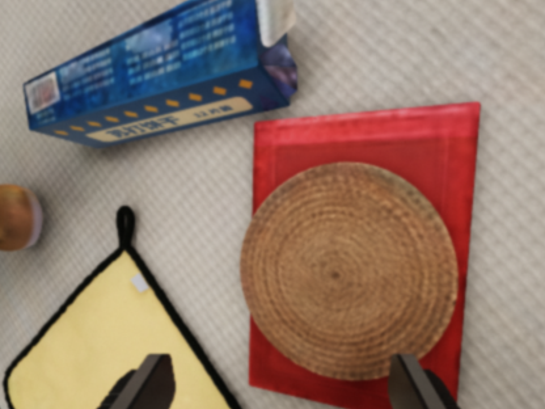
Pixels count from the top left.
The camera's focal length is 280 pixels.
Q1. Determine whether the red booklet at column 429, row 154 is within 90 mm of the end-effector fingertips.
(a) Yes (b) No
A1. (b) No

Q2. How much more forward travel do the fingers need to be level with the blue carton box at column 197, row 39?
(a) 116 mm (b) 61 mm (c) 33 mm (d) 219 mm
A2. (a) 116 mm

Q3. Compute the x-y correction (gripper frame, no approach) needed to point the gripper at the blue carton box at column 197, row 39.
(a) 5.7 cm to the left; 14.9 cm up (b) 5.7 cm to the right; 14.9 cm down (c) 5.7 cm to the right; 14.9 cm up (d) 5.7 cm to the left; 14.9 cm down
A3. (a) 5.7 cm to the left; 14.9 cm up

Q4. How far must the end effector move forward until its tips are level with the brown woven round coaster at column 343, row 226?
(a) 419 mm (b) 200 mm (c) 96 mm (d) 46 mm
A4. (c) 96 mm

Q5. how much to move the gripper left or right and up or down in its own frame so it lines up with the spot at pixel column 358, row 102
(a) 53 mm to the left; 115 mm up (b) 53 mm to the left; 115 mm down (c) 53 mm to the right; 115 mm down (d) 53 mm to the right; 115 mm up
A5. (d) 53 mm to the right; 115 mm up

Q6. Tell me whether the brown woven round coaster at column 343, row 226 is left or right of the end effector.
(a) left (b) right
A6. (b) right

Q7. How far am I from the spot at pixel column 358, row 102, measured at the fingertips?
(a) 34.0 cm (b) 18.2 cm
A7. (b) 18.2 cm

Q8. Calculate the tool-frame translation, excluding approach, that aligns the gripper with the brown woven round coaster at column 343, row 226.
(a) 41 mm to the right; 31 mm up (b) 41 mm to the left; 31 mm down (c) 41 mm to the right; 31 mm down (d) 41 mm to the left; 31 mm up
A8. (a) 41 mm to the right; 31 mm up

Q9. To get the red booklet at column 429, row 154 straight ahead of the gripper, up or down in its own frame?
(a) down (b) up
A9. (b) up

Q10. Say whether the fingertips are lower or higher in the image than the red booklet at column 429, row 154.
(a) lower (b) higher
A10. (a) lower

